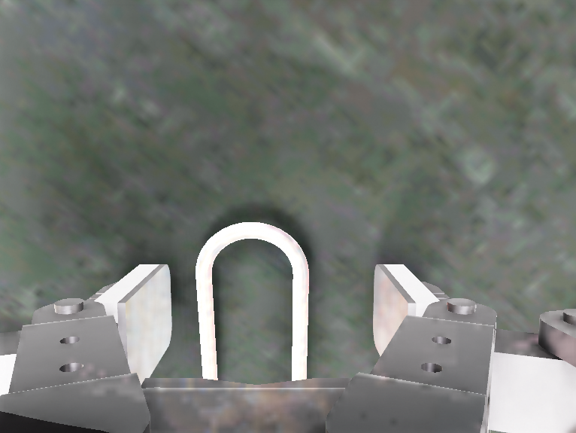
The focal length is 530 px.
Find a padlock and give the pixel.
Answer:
(271, 233)

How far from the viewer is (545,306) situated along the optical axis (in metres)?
0.153

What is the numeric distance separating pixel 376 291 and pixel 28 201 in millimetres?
94

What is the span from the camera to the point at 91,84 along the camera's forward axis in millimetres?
128

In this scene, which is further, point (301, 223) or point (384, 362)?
point (301, 223)

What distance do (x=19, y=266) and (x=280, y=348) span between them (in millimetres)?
78

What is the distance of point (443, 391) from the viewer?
49 millimetres

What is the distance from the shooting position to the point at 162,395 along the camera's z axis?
0.066 meters

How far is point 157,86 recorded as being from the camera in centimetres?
12.8

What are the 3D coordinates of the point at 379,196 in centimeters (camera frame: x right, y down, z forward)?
(2.4, -0.5, 14.0)

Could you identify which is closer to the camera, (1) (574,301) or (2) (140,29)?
(2) (140,29)

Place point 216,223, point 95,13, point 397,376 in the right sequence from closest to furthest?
point 397,376
point 95,13
point 216,223

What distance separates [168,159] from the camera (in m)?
0.135

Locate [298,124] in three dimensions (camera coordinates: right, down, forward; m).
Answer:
(0.003, -0.023, 0.132)

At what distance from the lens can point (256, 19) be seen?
0.123 metres

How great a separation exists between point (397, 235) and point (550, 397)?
0.208 ft

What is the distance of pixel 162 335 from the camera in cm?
13.3

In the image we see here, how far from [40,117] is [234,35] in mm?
52
